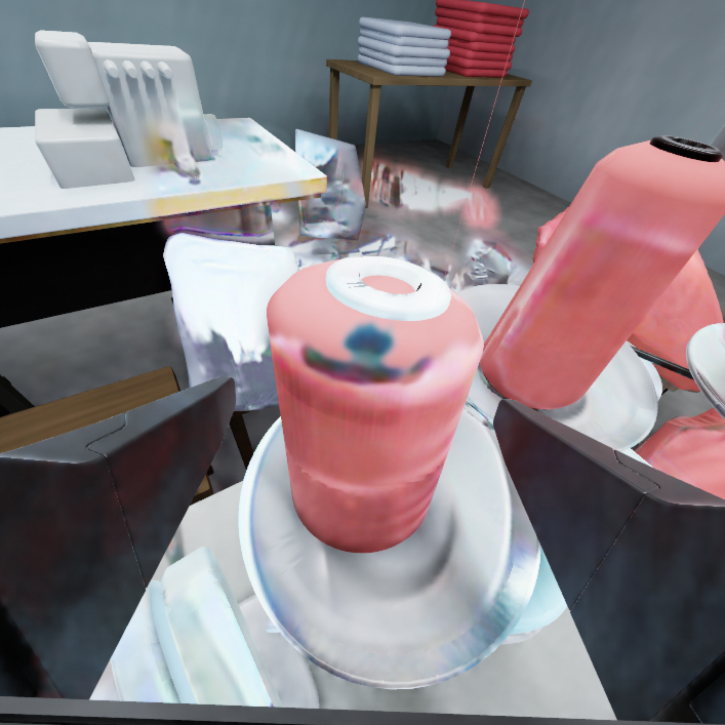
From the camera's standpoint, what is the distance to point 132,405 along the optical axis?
2.216 feet

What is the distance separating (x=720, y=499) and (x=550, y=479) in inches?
1.17

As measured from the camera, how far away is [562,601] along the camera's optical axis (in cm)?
15.9

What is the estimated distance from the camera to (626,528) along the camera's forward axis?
2.54 inches

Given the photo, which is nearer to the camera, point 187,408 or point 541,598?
point 187,408

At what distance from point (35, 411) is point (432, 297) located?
2.877 ft

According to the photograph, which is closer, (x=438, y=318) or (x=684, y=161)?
(x=438, y=318)

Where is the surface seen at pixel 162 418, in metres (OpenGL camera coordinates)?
(-0.043, -0.012, -0.071)

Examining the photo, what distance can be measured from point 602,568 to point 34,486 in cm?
10.2

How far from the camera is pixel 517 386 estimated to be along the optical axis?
0.619 feet

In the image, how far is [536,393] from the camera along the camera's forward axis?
7.33 inches

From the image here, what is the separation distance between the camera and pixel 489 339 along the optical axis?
0.204 metres

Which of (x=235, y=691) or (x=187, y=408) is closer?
(x=187, y=408)

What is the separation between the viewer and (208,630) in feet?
0.342

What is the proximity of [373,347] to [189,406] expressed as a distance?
4.7 centimetres

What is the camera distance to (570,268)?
0.154 meters

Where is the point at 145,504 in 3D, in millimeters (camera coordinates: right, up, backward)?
(-45, -30, -67)
